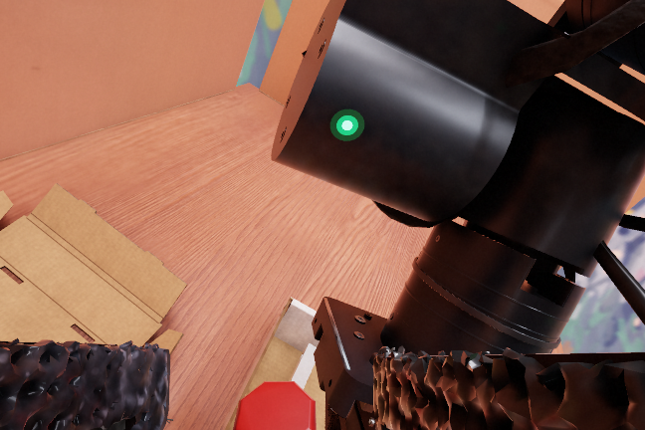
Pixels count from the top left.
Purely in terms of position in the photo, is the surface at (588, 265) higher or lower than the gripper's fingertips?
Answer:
Higher.
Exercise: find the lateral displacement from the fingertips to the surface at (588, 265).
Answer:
0.097 m right.
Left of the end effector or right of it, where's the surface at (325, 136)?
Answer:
Right.
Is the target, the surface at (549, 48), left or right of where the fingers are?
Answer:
Right.
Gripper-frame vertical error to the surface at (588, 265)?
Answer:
0.020 m up.
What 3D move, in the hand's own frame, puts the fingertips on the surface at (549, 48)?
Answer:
0.065 m right / 0.077 m up / 0.016 m forward.
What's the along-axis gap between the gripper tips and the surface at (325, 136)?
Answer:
Approx. 0.027 m.
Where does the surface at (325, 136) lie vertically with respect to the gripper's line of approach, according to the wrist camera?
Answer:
0.058 m up.
